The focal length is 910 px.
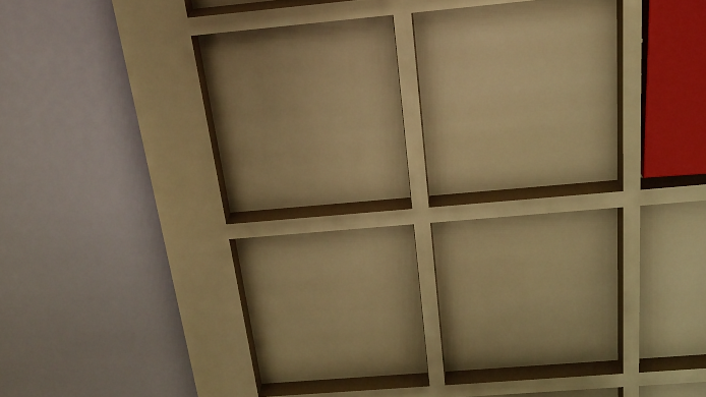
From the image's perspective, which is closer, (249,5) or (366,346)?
(249,5)

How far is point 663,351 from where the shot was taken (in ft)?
0.441

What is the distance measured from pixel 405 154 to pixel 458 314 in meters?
0.026

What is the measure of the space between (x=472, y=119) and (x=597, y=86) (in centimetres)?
1.7

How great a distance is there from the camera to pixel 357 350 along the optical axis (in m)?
0.137

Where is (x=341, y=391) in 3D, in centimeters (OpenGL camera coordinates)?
(-0.2, -2.9, -13.7)

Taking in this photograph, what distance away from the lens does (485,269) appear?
0.130 metres

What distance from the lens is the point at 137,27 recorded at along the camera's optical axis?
0.116 metres

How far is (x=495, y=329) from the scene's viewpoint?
0.441ft

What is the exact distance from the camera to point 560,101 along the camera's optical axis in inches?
4.72

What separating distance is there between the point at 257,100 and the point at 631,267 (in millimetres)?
56

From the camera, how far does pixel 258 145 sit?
12.5 cm

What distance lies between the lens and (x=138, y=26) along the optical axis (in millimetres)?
116

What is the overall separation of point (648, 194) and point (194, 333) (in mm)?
67

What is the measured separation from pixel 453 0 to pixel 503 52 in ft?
0.034

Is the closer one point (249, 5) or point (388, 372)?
point (249, 5)

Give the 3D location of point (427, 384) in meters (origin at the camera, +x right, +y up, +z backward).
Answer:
(0.011, -0.028, -0.136)

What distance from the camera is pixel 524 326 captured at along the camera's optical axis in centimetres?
13.4

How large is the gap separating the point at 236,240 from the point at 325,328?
19 mm

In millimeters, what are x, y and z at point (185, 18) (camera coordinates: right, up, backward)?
(-21, 23, -115)
